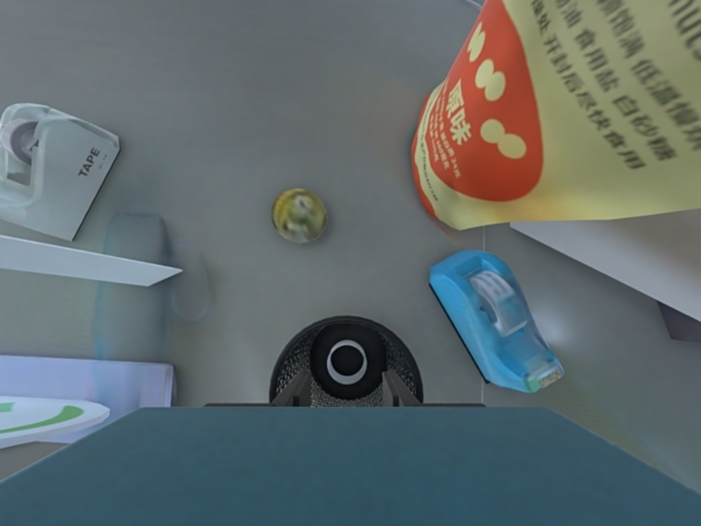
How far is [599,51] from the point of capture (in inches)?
4.21

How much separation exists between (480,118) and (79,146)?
1.108ft

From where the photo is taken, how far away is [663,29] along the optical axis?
92mm

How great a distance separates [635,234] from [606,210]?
0.141 metres

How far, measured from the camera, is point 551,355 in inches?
7.97

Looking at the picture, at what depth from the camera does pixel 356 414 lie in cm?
8.0

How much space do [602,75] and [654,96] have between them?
2.0 centimetres

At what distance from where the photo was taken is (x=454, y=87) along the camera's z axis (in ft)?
0.633

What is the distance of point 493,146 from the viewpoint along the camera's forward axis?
167mm

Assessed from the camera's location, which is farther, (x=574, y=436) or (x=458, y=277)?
(x=458, y=277)

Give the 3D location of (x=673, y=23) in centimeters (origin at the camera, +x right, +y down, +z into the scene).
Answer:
(10.8, -8.0, 9.0)

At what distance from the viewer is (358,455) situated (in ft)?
0.194

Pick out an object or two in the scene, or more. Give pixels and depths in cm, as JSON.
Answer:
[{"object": "white empty core", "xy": [352, 379], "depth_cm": 23.6}, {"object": "white slab", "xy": [30, 257], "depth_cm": 16.4}, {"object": "tape roll", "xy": [14, 135], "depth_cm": 21.8}, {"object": "blue tape dispenser", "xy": [511, 363], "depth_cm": 21.0}]

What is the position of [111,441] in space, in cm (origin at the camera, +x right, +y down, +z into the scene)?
(-5.8, 4.3, 6.5)

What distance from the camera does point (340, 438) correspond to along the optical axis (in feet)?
0.217

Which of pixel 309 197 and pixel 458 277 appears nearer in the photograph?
pixel 458 277

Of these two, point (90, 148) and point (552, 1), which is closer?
point (552, 1)

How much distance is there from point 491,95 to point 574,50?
0.046 m
